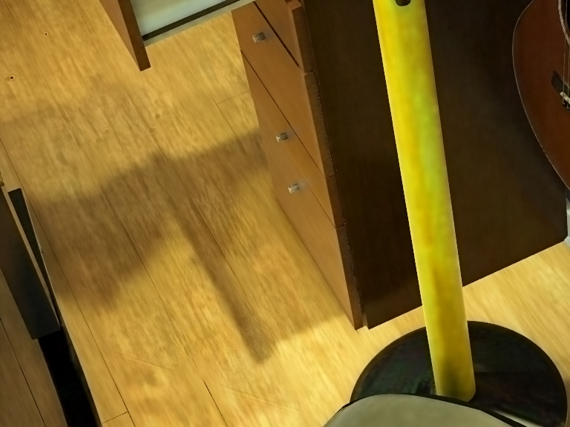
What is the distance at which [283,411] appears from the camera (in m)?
2.81

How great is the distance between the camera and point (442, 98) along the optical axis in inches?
101.54

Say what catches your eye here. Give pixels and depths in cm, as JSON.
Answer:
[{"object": "wooden drawer", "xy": [296, 37], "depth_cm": 239.2}]

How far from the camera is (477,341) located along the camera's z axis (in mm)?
2796

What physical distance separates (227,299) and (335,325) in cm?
20.9

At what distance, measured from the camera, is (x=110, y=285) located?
3.05 m

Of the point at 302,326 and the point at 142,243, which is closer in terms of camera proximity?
the point at 302,326

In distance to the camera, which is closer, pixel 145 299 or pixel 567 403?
pixel 567 403

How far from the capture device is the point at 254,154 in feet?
10.54

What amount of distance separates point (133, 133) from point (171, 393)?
0.64 m

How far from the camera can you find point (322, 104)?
2.49m

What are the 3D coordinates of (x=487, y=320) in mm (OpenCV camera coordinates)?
(345, 182, 2864)

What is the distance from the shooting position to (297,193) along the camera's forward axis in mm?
2894

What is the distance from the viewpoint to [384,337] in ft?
9.44

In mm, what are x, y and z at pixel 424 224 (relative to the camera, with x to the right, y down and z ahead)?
(196, 16, 2362)

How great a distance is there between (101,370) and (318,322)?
0.39 metres

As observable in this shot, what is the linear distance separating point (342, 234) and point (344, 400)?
0.956 feet

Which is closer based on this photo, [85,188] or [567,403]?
[567,403]
